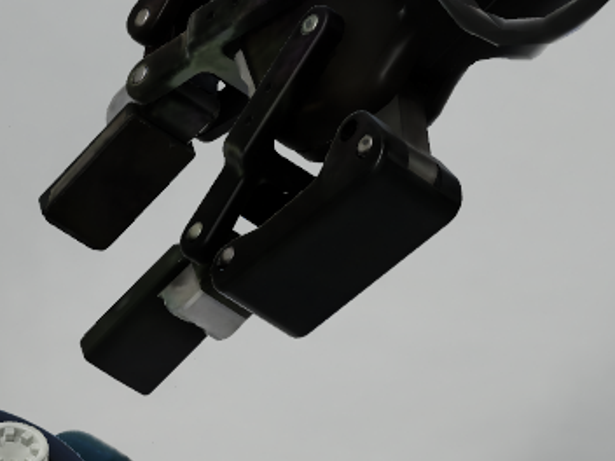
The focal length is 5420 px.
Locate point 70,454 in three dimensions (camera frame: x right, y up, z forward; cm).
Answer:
(-6.2, -5.9, 141.2)

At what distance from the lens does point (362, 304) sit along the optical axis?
5.356ft

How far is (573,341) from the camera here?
63.93 inches

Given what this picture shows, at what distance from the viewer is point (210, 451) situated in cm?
156.8

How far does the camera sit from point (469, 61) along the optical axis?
1282 mm

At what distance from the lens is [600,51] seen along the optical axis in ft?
5.759

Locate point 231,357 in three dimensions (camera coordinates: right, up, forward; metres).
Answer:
(-0.023, -0.038, 1.607)

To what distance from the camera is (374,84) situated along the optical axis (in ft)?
4.184

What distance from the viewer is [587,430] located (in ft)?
5.209

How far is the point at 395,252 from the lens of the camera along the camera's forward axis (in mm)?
1271

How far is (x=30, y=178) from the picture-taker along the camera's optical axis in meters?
1.676

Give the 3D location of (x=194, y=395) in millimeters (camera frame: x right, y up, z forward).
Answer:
(-33, -48, 1590)
